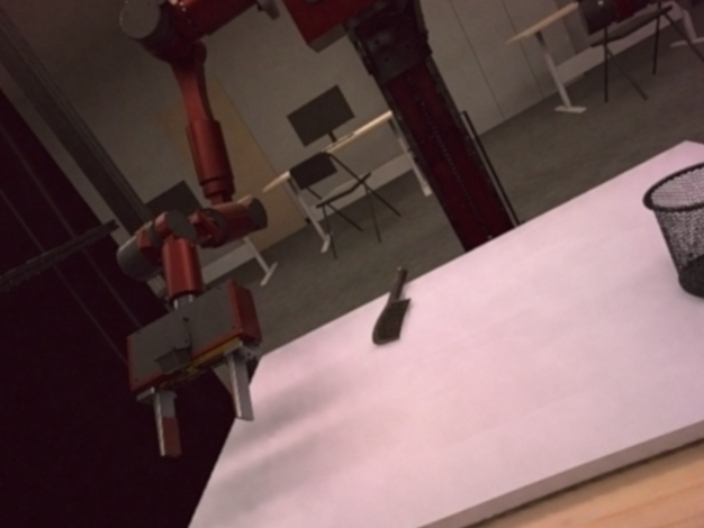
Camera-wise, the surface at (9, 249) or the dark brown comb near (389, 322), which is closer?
dark brown comb near (389, 322)
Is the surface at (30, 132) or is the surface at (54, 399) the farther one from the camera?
surface at (30, 132)
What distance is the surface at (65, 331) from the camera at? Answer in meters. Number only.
1.49
